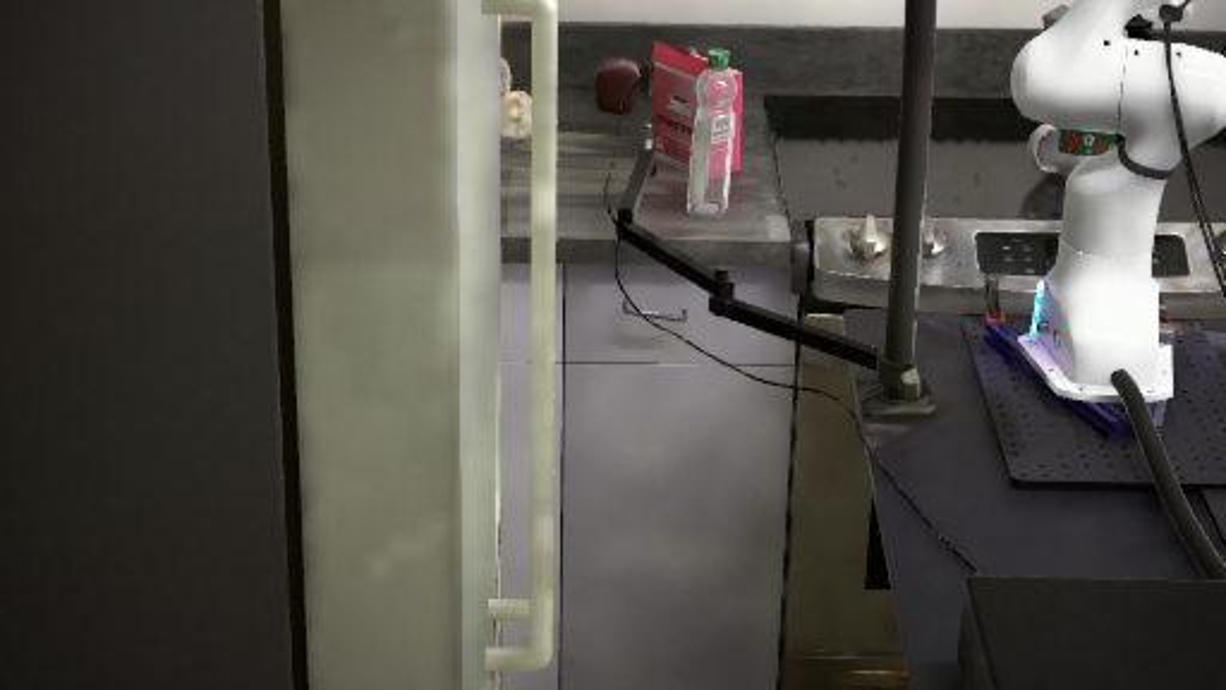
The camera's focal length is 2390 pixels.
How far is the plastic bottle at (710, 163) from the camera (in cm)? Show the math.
True span ≈ 20.4 cm
Edge pixels: (706, 217), (717, 72)
Apparent span = sqrt((717 - 706)^2 + (217 - 72)^2) = 145 px
Depth = focal length * true span / apparent span = 2390 * 20.4 / 145 = 336.2 cm
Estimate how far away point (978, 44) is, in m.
3.785
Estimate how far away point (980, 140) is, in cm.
359.4
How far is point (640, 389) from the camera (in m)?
3.347
